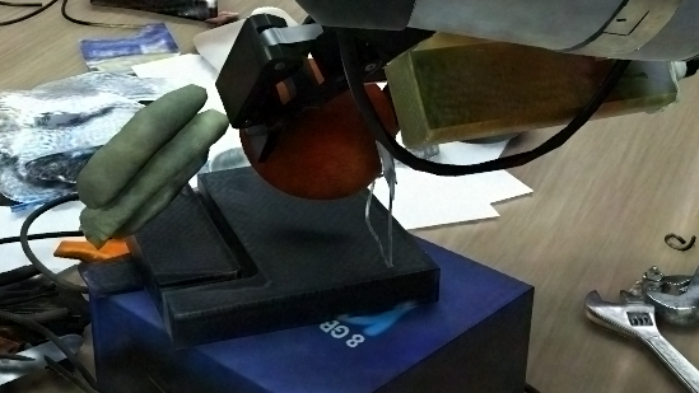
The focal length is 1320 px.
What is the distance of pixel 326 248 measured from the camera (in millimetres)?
726

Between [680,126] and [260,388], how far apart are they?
0.60m

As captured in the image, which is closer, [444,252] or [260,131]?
[260,131]

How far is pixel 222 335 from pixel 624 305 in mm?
299

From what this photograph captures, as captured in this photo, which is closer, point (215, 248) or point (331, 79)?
point (331, 79)

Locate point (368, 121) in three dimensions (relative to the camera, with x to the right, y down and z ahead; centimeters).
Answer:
(0.8, -3.0, 53.7)

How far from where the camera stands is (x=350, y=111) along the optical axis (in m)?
0.68

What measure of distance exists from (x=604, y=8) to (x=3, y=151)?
70.0 cm

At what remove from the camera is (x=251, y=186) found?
2.598 ft

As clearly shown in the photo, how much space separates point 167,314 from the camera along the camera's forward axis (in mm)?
680

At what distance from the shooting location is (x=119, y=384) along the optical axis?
739 millimetres

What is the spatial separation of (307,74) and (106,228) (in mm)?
125

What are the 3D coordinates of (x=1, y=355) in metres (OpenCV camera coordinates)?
(-0.205, 0.094, 0.767)

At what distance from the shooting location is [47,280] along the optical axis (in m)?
0.86

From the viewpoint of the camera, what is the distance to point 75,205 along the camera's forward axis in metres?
0.96

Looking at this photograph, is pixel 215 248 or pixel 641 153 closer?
pixel 215 248

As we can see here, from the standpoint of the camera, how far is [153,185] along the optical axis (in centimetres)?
66.1

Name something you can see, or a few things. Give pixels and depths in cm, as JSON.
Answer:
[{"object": "blue white packet", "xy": [120, 62], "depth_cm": 123.1}]
